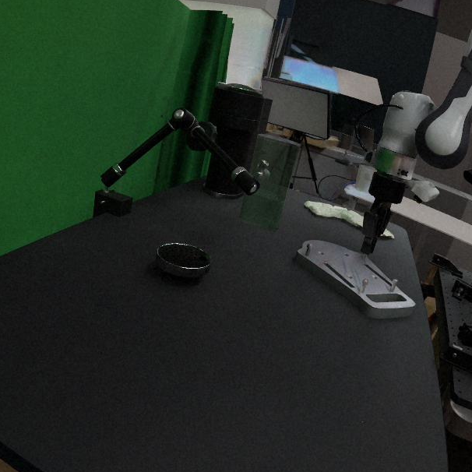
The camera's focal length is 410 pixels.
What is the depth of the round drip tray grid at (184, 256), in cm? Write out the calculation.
Actual size ≈ 8.4 cm
Opposite edges: (158, 251), (210, 261)
Apparent size = sqrt((210 - 158)^2 + (261 - 251)^2) = 53 px
Depth = focal length * actual size / apparent size = 410 * 8.4 / 53 = 65.0 cm
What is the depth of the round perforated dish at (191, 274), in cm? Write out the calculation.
Actual size ≈ 8.4 cm
Opposite edges: (155, 257), (209, 268)
Apparent size = sqrt((209 - 155)^2 + (268 - 257)^2) = 55 px
Depth = focal length * actual size / apparent size = 410 * 8.4 / 55 = 62.6 cm
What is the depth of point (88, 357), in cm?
45.0
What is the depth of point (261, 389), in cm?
45.7
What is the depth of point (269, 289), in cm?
68.6
